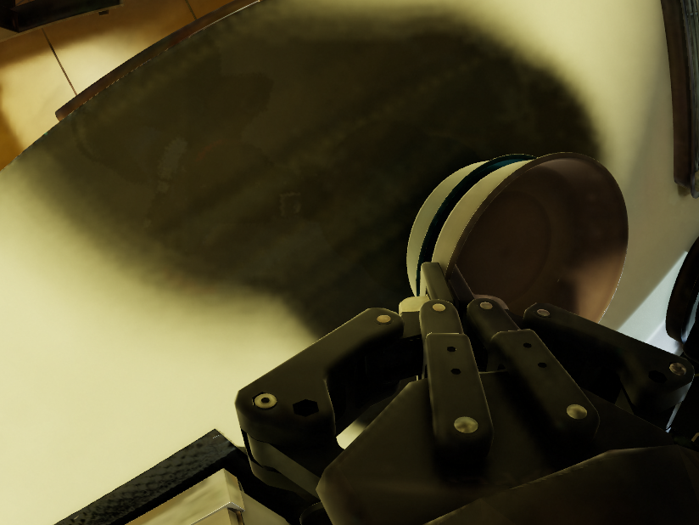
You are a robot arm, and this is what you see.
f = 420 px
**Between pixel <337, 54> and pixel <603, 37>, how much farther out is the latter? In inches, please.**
2.2

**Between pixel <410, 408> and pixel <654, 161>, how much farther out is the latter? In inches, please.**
8.8

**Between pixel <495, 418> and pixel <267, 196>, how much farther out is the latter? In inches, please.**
4.5

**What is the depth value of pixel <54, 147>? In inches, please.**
6.0

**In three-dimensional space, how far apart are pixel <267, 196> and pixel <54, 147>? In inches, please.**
4.2

